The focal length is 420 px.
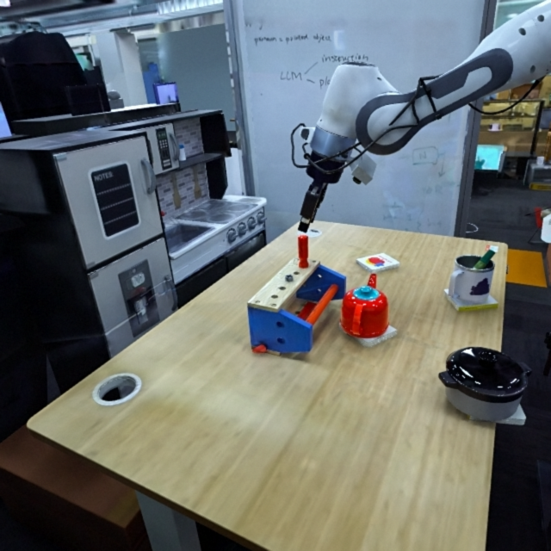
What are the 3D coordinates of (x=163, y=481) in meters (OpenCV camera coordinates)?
(-0.171, 0.314, 0.643)

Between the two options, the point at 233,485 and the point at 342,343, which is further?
the point at 342,343

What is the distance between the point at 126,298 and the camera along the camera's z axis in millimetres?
1173

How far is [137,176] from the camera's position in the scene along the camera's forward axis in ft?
3.737

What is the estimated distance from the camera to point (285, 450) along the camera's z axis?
2.245ft

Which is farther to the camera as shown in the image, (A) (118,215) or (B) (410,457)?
(A) (118,215)

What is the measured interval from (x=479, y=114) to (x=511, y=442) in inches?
51.75

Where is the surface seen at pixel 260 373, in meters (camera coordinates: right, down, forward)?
(-0.031, 0.199, 0.861)

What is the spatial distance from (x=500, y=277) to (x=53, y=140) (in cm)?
125.1

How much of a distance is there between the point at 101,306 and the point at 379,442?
773mm

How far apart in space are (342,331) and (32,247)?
0.826 m

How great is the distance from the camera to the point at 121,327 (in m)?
1.177

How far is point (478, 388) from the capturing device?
0.682 meters

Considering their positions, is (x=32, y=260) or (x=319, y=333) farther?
(x=32, y=260)

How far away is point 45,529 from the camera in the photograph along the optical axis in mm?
1360

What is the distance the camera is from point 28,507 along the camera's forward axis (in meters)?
1.341

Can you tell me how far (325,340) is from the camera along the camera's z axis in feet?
3.126

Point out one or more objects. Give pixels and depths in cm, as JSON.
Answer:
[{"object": "white book", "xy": [455, 301], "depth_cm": 105.3}, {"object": "red toy screwdriver", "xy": [300, 239], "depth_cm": 98.6}, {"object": "red teapot", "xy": [364, 313], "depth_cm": 90.2}, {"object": "pot", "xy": [477, 407], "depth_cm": 69.7}, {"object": "white cup", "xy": [475, 290], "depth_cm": 101.5}]
